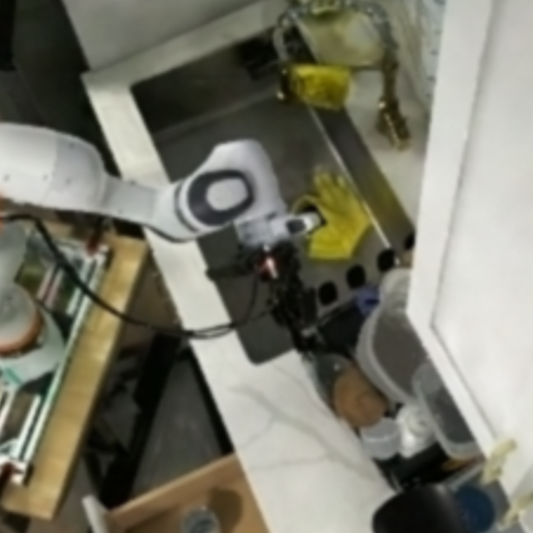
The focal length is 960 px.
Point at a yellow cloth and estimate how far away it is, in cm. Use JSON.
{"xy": [331, 83], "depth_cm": 186.0}
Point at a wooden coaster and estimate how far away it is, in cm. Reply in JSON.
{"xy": [362, 402], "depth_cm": 154.4}
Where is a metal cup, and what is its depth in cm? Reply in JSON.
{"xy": [199, 527], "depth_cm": 180.3}
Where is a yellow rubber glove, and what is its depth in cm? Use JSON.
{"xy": [350, 220], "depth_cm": 214.9}
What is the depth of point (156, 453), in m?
2.60
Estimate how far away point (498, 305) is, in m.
1.00
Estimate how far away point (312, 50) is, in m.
2.13
